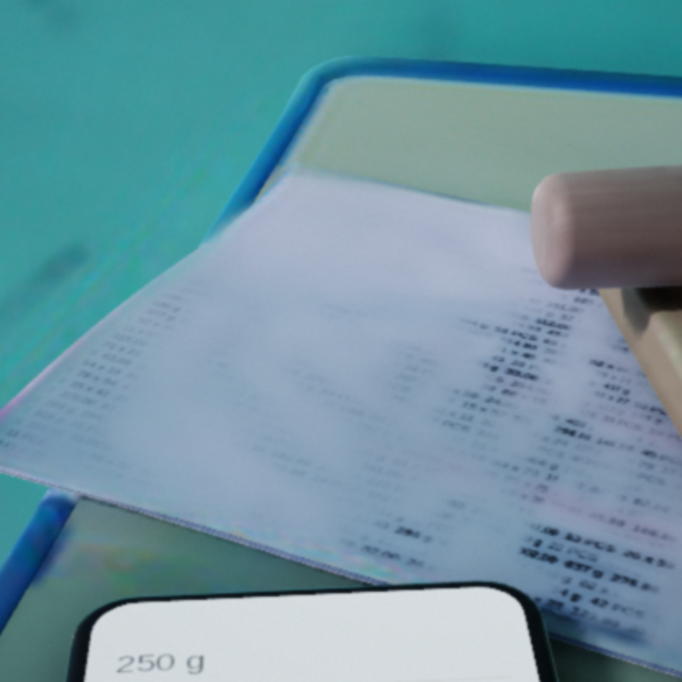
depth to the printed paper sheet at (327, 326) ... 36.1 cm
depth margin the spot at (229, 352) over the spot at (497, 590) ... 8.4 cm
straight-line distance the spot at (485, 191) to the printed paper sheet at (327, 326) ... 8.8 cm
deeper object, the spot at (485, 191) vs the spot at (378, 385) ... the spot at (485, 191)
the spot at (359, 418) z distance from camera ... 32.8 cm
